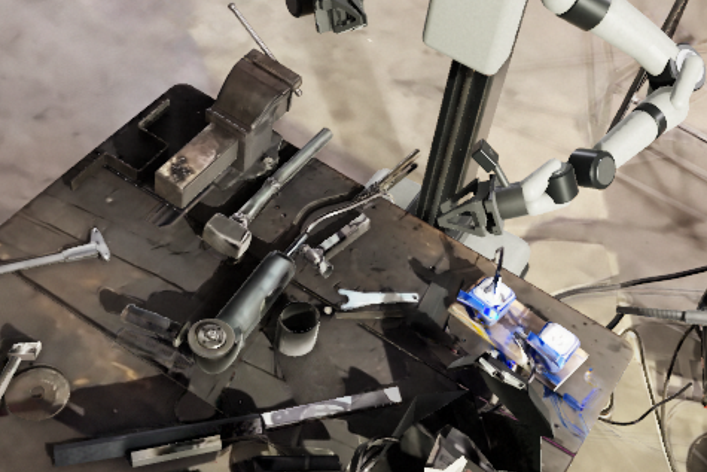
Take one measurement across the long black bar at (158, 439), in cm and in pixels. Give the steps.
Real size: about 29.8 cm
Opposite edges: (53, 456), (260, 423)
Size in the image = sqrt((260 - 53)^2 + (456 - 423)^2) = 210 px
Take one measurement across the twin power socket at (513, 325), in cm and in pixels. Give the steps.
Real size: about 22.2 cm
Opposite edges: (467, 290), (574, 370)
Size in the image = sqrt((574 - 467)^2 + (370 - 290)^2) = 134 px
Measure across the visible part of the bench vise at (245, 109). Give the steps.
Real size: about 21.3 cm
Opposite edges: (234, 182), (253, 65)
Size in the image = sqrt((253 - 234)^2 + (182 - 65)^2) = 119 px
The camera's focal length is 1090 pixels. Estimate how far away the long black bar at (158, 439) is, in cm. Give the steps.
Distance from the camera = focal length * real size / size in the image = 1090 * 29.8 / 210 = 154.7 cm
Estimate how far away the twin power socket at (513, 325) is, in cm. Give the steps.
Distance from the camera = focal length * real size / size in the image = 1090 * 22.2 / 134 = 180.6 cm
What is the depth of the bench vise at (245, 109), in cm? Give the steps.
Distance from the camera = focal length * real size / size in the image = 1090 * 21.3 / 119 = 195.1 cm
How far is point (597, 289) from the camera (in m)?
3.009
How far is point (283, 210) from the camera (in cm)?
195.6
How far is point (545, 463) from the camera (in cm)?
171.8
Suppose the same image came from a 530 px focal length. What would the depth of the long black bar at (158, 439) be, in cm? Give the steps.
Distance from the camera = focal length * real size / size in the image = 530 * 29.8 / 210 = 75.2 cm
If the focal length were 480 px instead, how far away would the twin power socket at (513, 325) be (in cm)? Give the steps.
Distance from the camera = focal length * real size / size in the image = 480 * 22.2 / 134 = 79.5 cm
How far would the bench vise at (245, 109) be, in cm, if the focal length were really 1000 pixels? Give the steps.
Distance from the camera = focal length * real size / size in the image = 1000 * 21.3 / 119 = 179.0 cm
